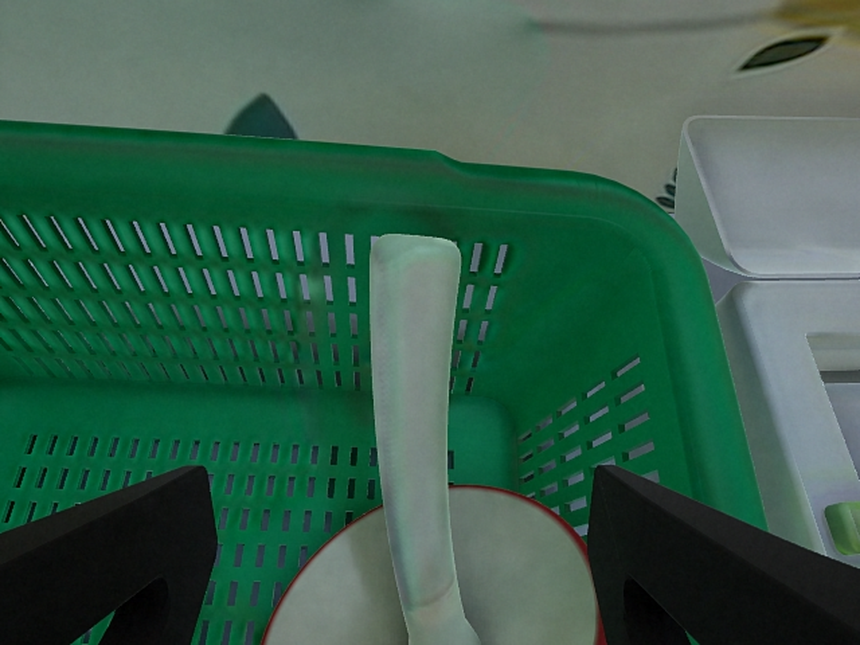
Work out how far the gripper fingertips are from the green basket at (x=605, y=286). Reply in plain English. 10.4 cm, roughly.
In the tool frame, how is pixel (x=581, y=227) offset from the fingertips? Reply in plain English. Go 4.4 cm to the right, 2.3 cm up and 8.6 cm forward.
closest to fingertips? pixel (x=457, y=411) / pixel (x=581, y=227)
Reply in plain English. Pixel (x=581, y=227) is the closer one.
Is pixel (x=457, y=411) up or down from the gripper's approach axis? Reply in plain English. Move down.
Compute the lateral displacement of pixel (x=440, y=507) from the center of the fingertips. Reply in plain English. Approximately 0.6 cm to the right.
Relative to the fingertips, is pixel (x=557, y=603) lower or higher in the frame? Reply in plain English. Pixel (x=557, y=603) is lower in the frame.
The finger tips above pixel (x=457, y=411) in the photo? No.
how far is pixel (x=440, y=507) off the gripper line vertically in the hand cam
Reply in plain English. Looks like 4.0 cm down.
